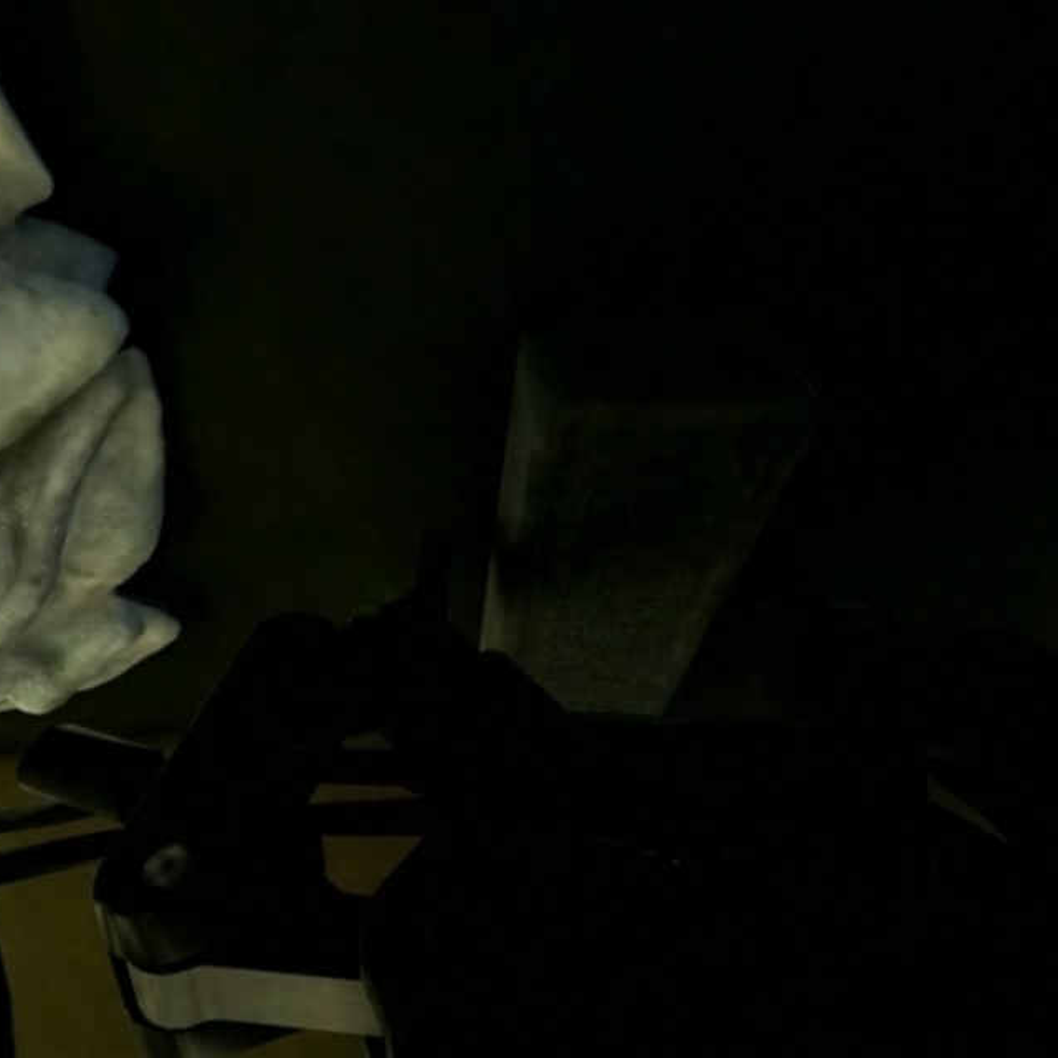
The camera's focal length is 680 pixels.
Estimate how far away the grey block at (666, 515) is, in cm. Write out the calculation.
Actual size ≈ 5.4 cm
Edge pixels: (499, 493), (762, 528)
Apparent size = sqrt((762 - 499)^2 + (528 - 493)^2) = 265 px
Depth = focal length * actual size / apparent size = 680 * 5.4 / 265 = 13.9 cm
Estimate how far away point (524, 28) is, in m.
0.10
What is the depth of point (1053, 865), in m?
0.10
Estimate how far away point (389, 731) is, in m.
0.12
